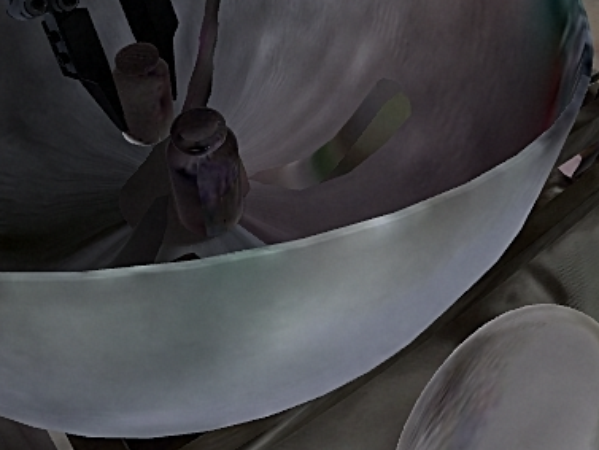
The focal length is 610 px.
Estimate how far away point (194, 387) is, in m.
0.103
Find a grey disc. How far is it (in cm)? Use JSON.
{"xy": [523, 374], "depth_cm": 25.0}
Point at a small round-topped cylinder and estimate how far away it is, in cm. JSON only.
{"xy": [140, 70], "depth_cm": 23.8}
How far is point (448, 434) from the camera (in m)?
0.249
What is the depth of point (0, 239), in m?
0.243
